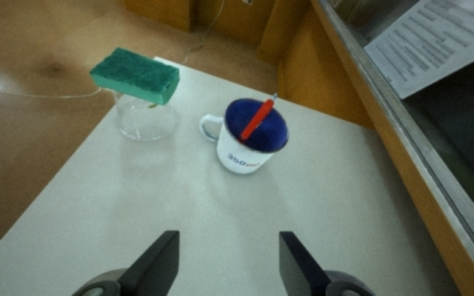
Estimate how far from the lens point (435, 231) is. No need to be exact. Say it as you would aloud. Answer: twenty-two centimetres
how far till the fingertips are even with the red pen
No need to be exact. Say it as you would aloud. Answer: fourteen centimetres
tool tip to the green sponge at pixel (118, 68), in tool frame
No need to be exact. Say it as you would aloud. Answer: fourteen centimetres to the left, then sixteen centimetres up, then nine centimetres forward
